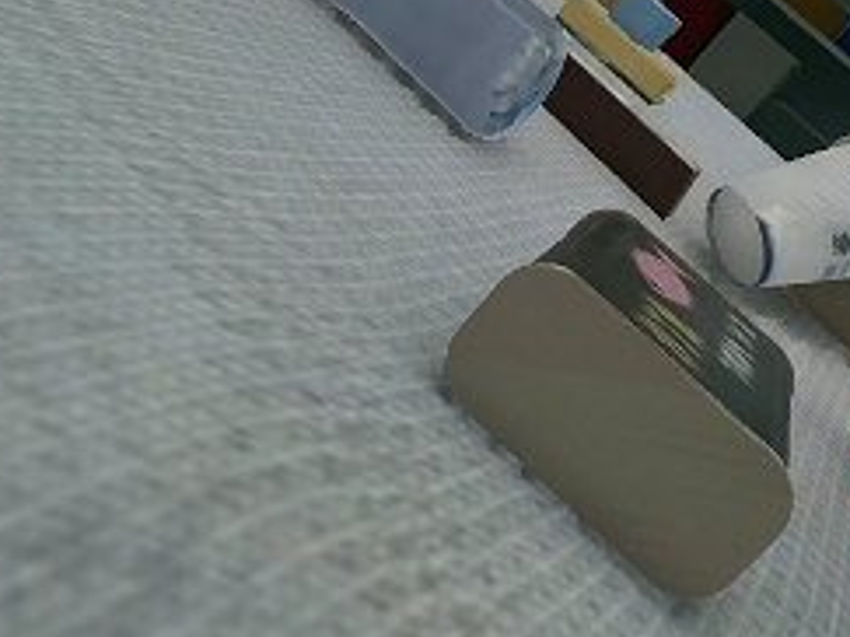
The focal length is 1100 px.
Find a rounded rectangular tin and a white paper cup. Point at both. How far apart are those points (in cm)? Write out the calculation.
Rounded rectangular tin: pixel (638, 365), depth ≈ 24.5 cm
White paper cup: pixel (767, 229), depth ≈ 53.4 cm
Difference across the image ≈ 8.4 cm
Depth difference = 53.4 - 24.5 = 28.9 cm
Straight-line distance = √(difference across the image² + depth difference²) = √(8.4² + 28.9²) = 30.1 cm
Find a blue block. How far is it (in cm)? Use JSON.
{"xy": [645, 19], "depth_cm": 91.6}
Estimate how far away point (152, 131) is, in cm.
26.0
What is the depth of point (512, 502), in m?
0.24
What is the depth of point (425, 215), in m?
0.34
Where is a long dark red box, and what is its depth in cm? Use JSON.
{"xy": [578, 110], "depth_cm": 59.0}
